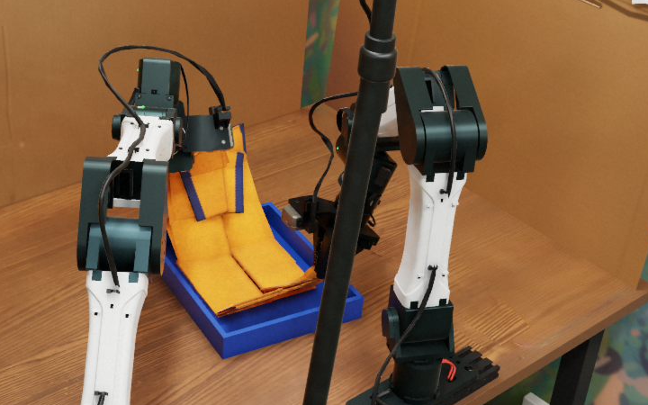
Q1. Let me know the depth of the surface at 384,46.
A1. approx. 1.04 m

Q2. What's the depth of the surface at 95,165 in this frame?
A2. approx. 1.20 m

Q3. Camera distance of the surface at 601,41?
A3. approx. 1.74 m

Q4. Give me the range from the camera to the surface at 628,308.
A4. approx. 1.77 m

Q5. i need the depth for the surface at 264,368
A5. approx. 1.55 m

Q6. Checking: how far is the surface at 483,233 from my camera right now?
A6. approx. 1.91 m

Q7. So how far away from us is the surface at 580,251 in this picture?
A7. approx. 1.87 m

